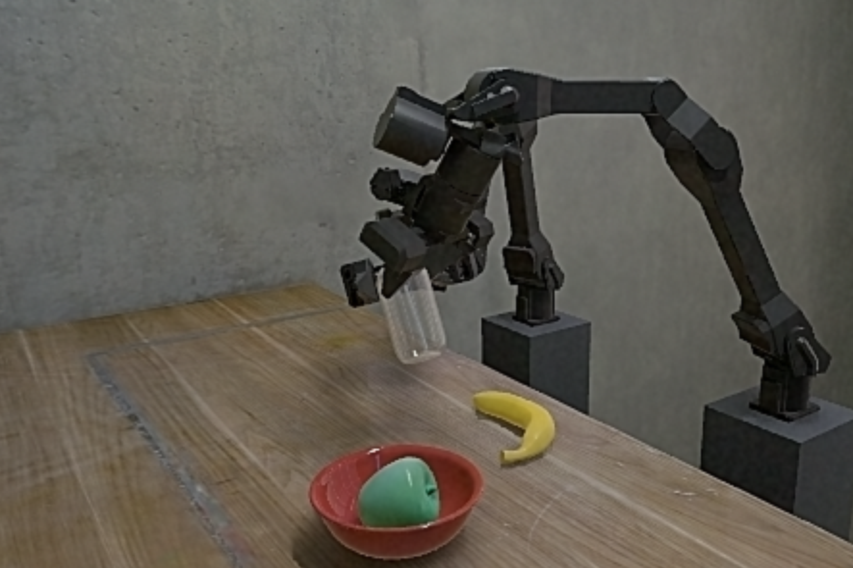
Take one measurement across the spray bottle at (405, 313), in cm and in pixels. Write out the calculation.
Actual size ≈ 6.1 cm
Edge pixels: (385, 319), (436, 305)
Size in pixels = √((436 − 385)² + (319 − 305)²) = 53 px
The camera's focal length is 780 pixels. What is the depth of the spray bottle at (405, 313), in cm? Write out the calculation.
Depth = focal length × actual size / size in pixels = 780 × 6.1 / 53 = 89.8 cm
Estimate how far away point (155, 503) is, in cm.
80.9
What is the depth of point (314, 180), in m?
1.65
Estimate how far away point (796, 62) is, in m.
2.44
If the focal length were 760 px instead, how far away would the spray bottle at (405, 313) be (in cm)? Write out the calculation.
Depth = focal length × actual size / size in pixels = 760 × 6.1 / 53 = 87.5 cm
